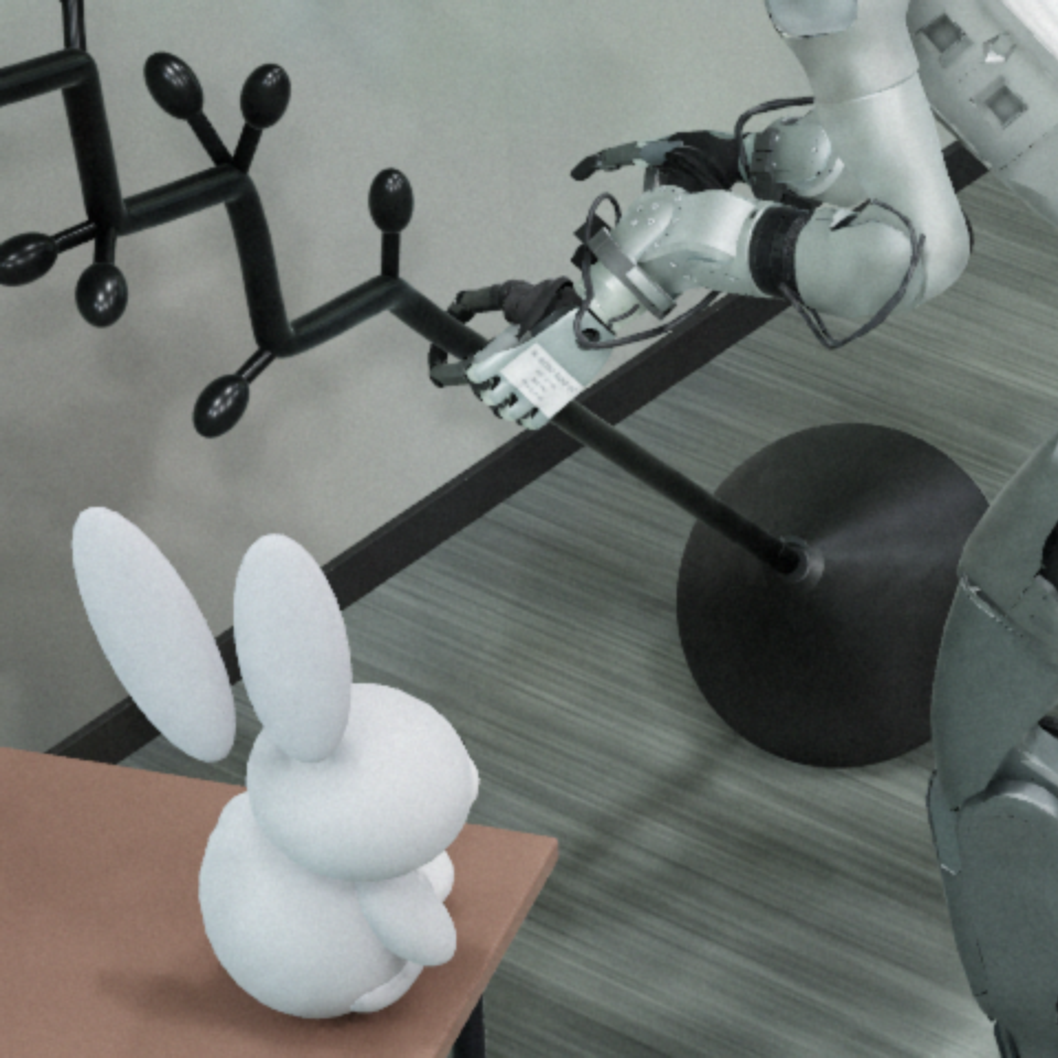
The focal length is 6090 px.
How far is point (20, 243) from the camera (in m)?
3.437
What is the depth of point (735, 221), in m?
3.879
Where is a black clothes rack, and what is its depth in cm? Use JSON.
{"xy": [867, 585], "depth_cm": 464.8}
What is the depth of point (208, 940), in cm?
333.6
